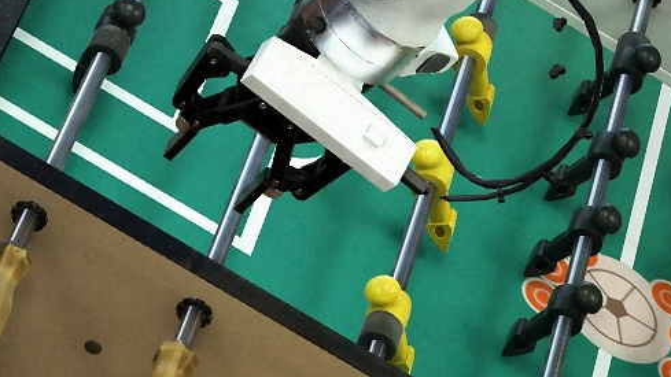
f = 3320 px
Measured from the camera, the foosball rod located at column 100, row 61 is 2.7 m away.
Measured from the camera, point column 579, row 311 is 2.8 m away.
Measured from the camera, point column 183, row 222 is 2.8 m away.
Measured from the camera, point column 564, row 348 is 2.8 m away.
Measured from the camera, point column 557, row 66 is 2.3 m away.
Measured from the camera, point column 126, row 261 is 2.6 m away.
